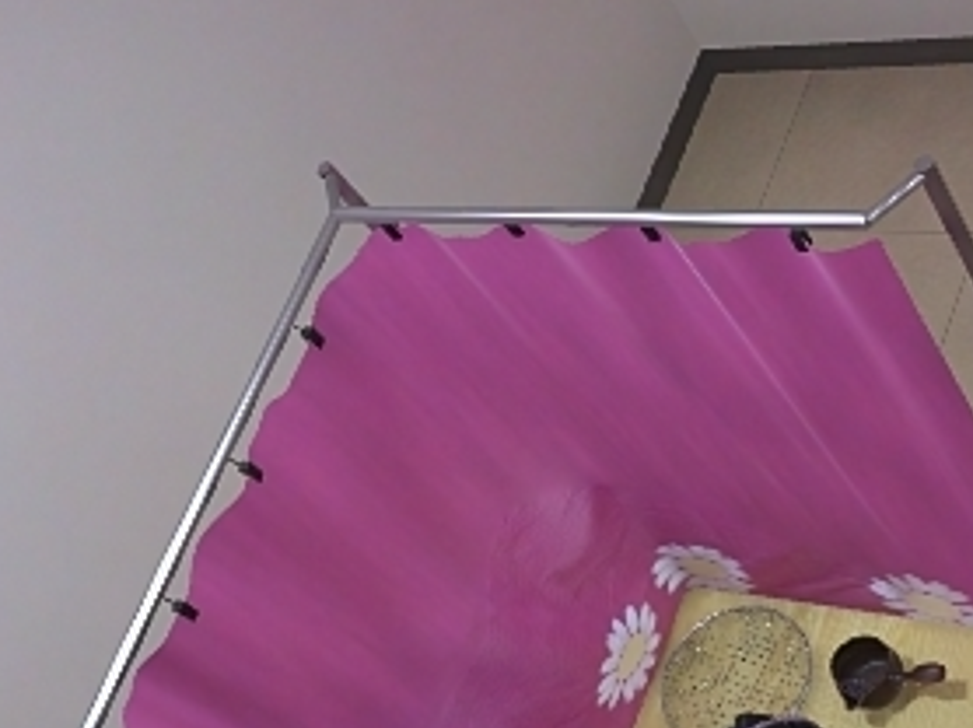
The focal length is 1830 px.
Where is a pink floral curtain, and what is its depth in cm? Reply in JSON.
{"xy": [638, 358], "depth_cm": 239.5}
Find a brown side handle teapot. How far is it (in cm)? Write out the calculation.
Position in the image: (862, 684)
Opposite edges: (868, 633), (899, 696)
Apparent span = √((899 - 868)² + (696 - 633)²) = 70 px
True span ≈ 10.7 cm
Distance from the camera = focal length × true span / apparent span = 1830 × 10.7 / 70 = 279.7 cm
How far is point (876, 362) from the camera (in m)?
2.185
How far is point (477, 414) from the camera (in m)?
2.561
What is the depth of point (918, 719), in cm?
279.4
